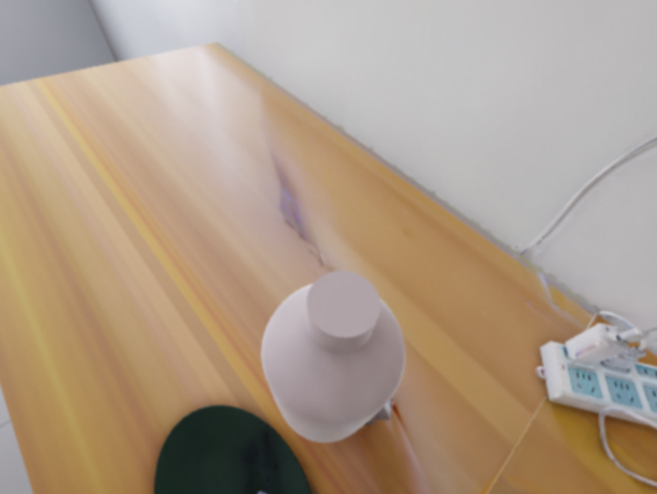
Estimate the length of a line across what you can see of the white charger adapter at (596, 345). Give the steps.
Real size ~ 3.7 cm
Edge pixels: (589, 329), (602, 360)
Size in the image = sqrt((602 - 589)**2 + (360 - 329)**2) = 34 px
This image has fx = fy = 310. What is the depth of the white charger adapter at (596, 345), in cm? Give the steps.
Distance = focal length * real size / size in the image = 310 * 3.7 / 34 = 33.7 cm
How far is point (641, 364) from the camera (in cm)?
36.8
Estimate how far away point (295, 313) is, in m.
0.170
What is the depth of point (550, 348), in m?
0.377
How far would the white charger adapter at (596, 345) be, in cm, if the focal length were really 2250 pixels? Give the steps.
Distance = focal length * real size / size in the image = 2250 * 3.7 / 34 = 244.9 cm
